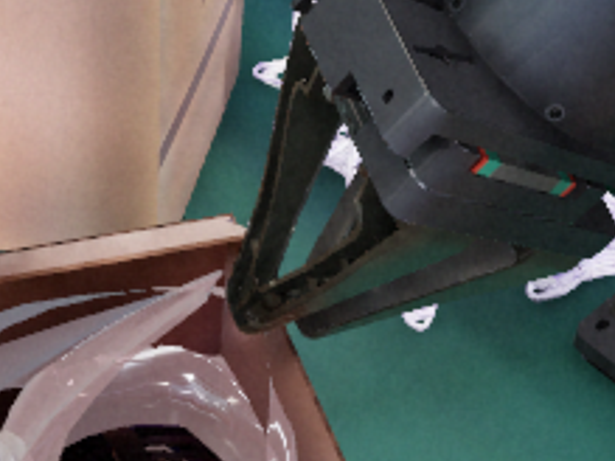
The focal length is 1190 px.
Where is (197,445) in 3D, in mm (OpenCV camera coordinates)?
(-32, 66, 376)

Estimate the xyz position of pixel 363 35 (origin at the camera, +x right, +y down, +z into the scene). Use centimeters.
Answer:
(1.0, -3.5, 21.8)

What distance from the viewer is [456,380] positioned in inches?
25.01

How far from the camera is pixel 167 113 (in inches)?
23.75

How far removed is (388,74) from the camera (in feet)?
0.694

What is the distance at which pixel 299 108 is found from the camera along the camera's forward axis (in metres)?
0.272

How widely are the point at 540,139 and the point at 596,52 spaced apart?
1.9 cm

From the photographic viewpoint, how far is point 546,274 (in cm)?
27.0

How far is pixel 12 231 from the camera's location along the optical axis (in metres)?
0.663

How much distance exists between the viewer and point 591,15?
0.708ft

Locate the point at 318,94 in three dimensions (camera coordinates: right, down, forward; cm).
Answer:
(0.3, -3.0, 26.4)

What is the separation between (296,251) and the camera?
692mm

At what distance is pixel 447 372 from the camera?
63.9 cm
